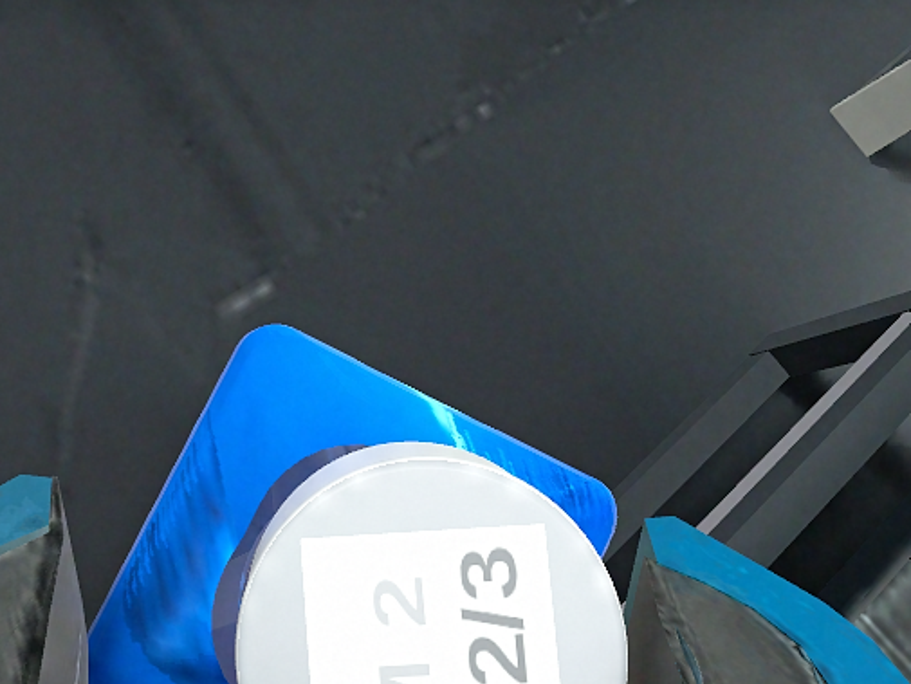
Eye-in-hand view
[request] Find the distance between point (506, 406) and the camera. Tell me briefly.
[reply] It's 31.6cm away.
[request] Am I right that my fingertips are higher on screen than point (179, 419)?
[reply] No.
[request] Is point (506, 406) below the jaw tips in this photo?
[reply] No.
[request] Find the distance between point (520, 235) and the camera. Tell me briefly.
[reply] It's 32.7cm away.
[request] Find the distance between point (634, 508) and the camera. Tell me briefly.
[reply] It's 30.6cm away.
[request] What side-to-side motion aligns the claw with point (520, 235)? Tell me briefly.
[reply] It's 6.0cm to the right.
